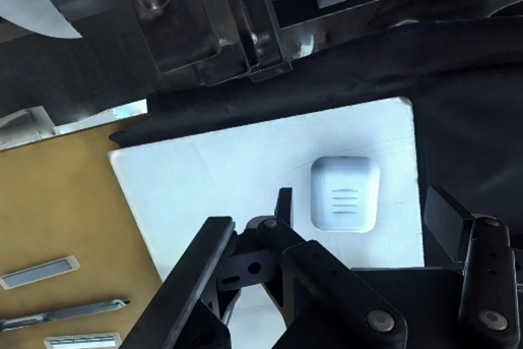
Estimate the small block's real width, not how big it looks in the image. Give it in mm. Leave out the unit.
42
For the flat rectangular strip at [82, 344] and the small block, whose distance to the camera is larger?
flat rectangular strip
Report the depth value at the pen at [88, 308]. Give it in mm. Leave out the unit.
257
